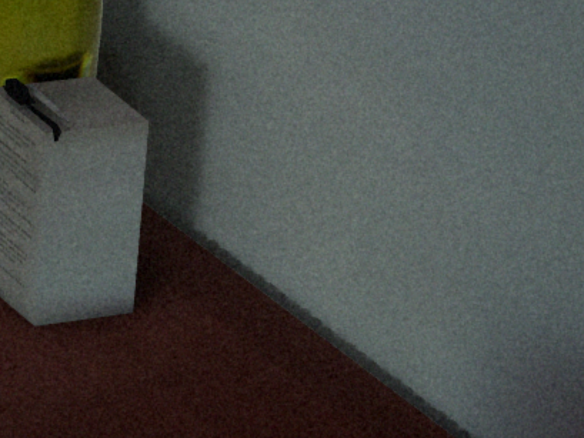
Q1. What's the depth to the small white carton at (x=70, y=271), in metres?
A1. 1.68 metres.

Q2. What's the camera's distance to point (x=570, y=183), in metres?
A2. 1.50 metres.

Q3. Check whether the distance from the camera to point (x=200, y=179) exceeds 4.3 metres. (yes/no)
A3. No.

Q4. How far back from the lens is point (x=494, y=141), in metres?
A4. 1.54 metres.

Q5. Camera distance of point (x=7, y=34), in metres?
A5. 1.63 metres.

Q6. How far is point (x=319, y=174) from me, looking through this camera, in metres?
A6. 1.68 metres.

